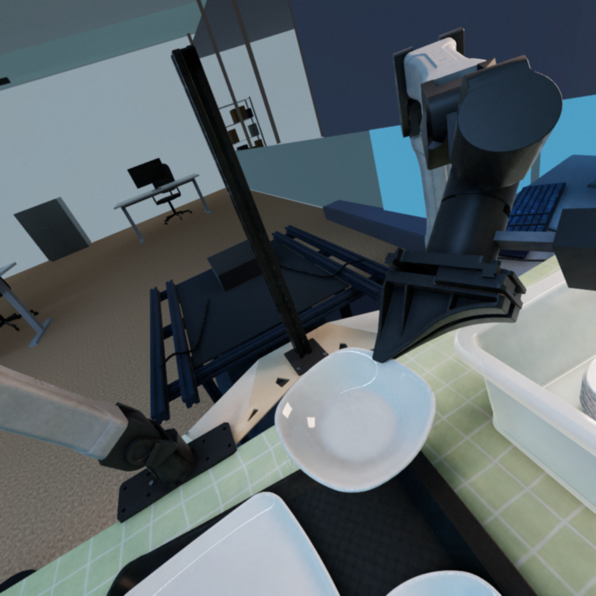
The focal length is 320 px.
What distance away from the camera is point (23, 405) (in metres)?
0.357

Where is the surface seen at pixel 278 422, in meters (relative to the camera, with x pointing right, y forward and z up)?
(-0.017, 0.283, -0.110)

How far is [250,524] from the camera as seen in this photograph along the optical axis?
40.7cm

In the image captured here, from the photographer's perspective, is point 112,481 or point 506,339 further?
point 112,481

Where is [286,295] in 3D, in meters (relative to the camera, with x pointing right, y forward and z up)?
(-0.023, 0.603, 0.004)

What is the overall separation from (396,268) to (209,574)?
0.413 m

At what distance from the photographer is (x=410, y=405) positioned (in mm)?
273

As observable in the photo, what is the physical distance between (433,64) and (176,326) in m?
0.935

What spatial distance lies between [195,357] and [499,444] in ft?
2.355

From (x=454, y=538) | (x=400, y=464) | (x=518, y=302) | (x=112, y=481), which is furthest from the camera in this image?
(x=112, y=481)

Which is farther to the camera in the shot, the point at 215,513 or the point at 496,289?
the point at 215,513

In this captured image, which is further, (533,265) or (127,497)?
(533,265)

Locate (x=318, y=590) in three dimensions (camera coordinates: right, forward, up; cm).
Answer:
(2.2, 33.3, -30.5)

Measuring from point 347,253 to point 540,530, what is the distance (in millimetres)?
855

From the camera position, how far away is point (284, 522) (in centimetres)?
39.3

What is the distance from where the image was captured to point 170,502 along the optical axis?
1.602 feet

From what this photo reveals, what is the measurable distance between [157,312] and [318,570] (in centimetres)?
100.7

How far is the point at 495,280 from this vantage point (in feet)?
0.745

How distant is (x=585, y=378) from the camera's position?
0.365 meters

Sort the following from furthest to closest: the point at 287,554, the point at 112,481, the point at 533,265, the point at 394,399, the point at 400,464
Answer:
the point at 112,481 > the point at 533,265 > the point at 287,554 > the point at 394,399 > the point at 400,464

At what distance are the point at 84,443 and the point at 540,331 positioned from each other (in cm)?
60.2

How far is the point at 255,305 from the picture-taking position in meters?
1.020

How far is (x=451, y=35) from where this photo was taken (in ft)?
1.393
